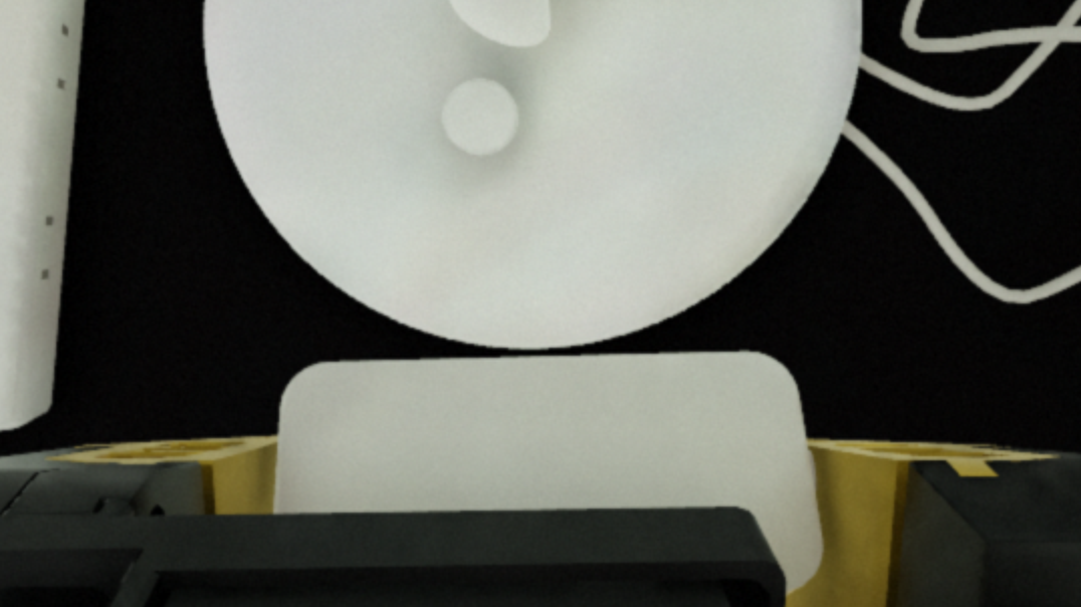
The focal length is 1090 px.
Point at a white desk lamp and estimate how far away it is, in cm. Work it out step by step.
Pixel: (533, 75)
Edge pixels: (205, 39), (861, 39)
Span in the image = 861 − 205 = 656 px
Real span ≈ 15.0 cm
Depth = focal length × real span / span in the image = 1090 × 15.0 / 656 = 24.9 cm
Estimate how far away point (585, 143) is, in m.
0.248
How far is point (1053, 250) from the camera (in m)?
0.256
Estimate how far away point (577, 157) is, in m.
0.248
